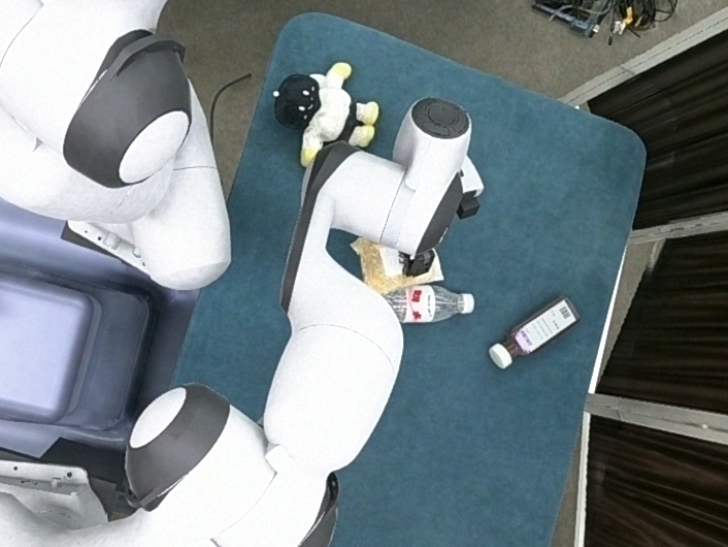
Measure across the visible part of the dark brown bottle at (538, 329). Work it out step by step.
Physical size ≈ 14.1 cm
Edges: (507, 351), (573, 305)
Size in pixels = √((573 − 507)² + (351 − 305)²) = 80 px
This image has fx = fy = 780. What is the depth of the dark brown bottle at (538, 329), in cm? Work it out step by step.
Depth = focal length × physical size / size in pixels = 780 × 14.1 / 80 = 137.5 cm
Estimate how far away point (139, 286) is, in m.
1.577
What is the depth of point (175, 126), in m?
0.556
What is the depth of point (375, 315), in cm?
74.1
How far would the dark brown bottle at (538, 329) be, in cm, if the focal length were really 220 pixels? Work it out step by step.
Depth = focal length × physical size / size in pixels = 220 × 14.1 / 80 = 38.8 cm
